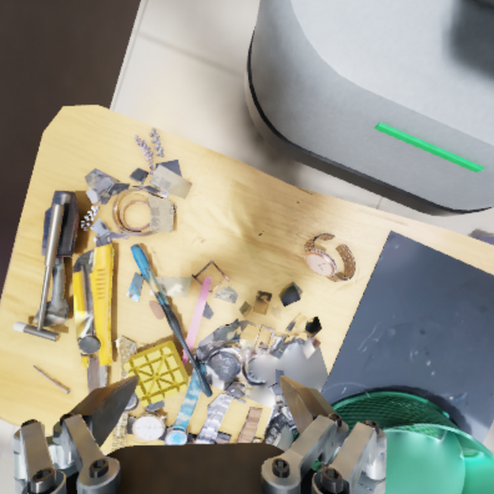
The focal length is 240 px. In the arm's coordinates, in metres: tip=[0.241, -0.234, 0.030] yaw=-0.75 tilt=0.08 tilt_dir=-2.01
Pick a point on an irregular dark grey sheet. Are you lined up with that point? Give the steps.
Irregular dark grey sheet: at (297, 367)
Spot straight below the gripper: (211, 324)
Error right in the picture ≈ 0.112 m
Error up in the picture ≈ -0.057 m
Picture right, in the arm's axes = (cos(yaw), sin(yaw)) = (cos(-0.75), sin(-0.75)) = (0.732, -0.682)
Picture up, in the arm's axes = (-sin(yaw), cos(yaw)) = (0.682, 0.732)
Move = error right * picture right + error up * picture up = 0.112 * (0.732, -0.682) + (-0.057) * (0.682, 0.732) = (0.043, -0.118) m
Goal = tip + move = (0.241, -0.234) + (0.043, -0.118) = (0.284, -0.352) m
Distance to move = sqrt(0.043^2 + (-0.118)^2) = 0.126 m
Lined up (within 0.02 m)? 0.126 >= 0.02, so no
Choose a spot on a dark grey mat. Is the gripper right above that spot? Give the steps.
Dark grey mat: at (409, 334)
Spot straight below the gripper: (211, 324)
Error right in the picture ≈ 0.258 m
Error up in the picture ≈ -0.014 m
Picture right, in the arm's axes = (cos(yaw), sin(yaw)) = (cos(-0.75), sin(-0.75)) = (0.732, -0.682)
Picture up, in the arm's axes = (-sin(yaw), cos(yaw)) = (0.682, 0.732)
Move = error right * picture right + error up * picture up = 0.258 * (0.732, -0.682) + (-0.014) * (0.682, 0.732) = (0.179, -0.186) m
Goal = tip + move = (0.241, -0.234) + (0.179, -0.186) = (0.420, -0.420) m
Distance to move = sqrt(0.179^2 + (-0.186)^2) = 0.258 m
Lined up (within 0.02 m)? 0.258 >= 0.02, so no
